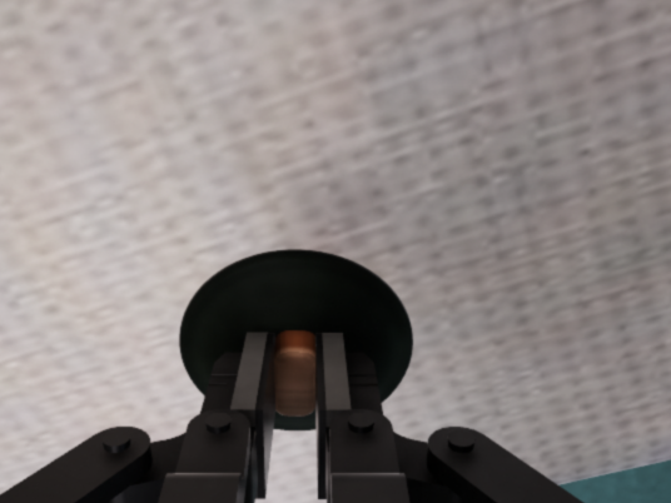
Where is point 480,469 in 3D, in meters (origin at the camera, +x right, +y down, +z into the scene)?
(0.025, 0.038, 0.131)

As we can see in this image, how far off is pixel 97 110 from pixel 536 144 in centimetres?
14.3

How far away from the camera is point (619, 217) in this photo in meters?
0.268

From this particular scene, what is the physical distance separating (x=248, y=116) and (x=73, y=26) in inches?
2.29

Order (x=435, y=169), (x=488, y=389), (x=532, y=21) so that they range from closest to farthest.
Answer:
(x=532, y=21), (x=435, y=169), (x=488, y=389)

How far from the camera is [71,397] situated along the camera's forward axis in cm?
30.4

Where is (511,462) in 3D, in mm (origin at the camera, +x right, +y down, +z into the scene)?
(31, 37, 133)

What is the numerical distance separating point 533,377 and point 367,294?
0.494 ft

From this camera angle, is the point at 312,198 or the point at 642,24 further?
the point at 312,198

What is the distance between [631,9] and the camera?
227 mm

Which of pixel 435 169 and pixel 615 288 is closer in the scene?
pixel 435 169

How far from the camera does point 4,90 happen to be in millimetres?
230

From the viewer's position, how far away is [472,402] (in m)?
0.316

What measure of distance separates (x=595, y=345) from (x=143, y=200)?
0.184 m

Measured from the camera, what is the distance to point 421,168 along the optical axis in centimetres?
25.3

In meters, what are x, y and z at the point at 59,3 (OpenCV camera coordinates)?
(-0.080, -0.072, 0.217)

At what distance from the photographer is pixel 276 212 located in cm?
26.0

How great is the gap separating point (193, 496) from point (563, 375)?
22.6 cm

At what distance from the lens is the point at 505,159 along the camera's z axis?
25.3cm

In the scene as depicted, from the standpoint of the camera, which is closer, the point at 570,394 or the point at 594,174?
the point at 594,174

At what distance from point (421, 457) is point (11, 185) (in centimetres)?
17.5

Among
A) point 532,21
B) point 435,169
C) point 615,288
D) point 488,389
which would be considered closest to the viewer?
point 532,21

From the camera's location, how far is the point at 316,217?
26.2 cm
